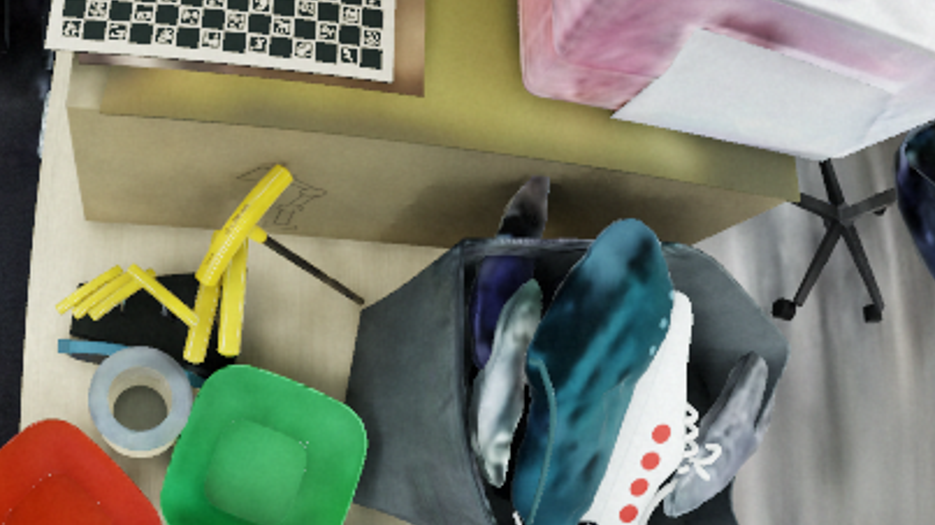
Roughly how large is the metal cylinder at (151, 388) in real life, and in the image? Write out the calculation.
Physical size ≈ 10.1 cm
Endpoints: (104, 436), (178, 362)
Size in the image = √((178 − 104)² + (436 − 362)²) = 105 px
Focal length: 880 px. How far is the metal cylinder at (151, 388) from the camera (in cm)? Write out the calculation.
Distance = focal length × physical size / size in the image = 880 × 10.1 / 105 = 84.6 cm
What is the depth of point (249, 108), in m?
0.71
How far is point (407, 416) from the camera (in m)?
0.91
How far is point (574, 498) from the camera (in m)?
0.79
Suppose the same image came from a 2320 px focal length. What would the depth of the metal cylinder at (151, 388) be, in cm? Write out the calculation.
Distance = focal length × physical size / size in the image = 2320 × 10.1 / 105 = 223.2 cm
